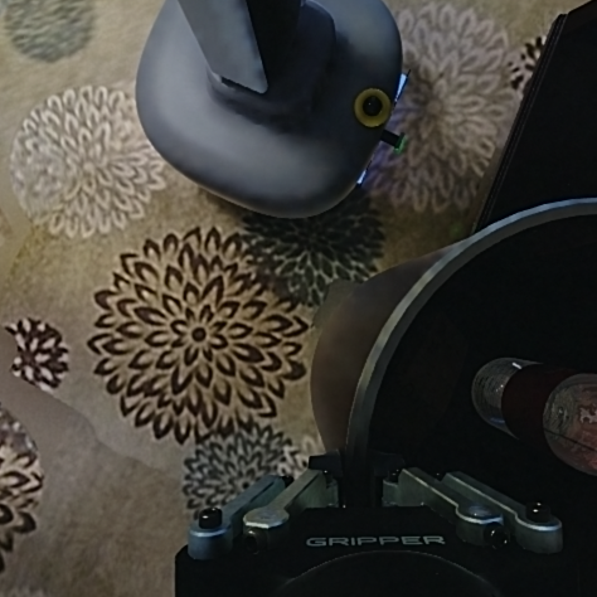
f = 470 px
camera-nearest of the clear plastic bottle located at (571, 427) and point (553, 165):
The clear plastic bottle located at (571, 427)
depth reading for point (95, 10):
1.3 metres
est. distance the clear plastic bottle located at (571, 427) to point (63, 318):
1.3 metres
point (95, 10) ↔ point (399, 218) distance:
1.0 metres
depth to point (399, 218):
1.2 metres
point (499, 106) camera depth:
1.2 metres
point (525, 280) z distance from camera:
0.3 metres
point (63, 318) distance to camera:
1.3 metres
